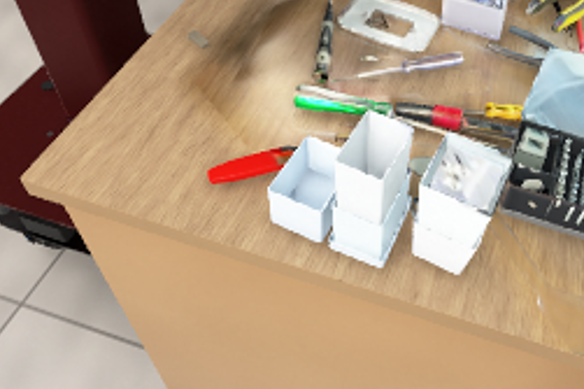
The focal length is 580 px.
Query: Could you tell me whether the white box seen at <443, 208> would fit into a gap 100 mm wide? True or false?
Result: true
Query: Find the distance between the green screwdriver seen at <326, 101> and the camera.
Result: 655 mm
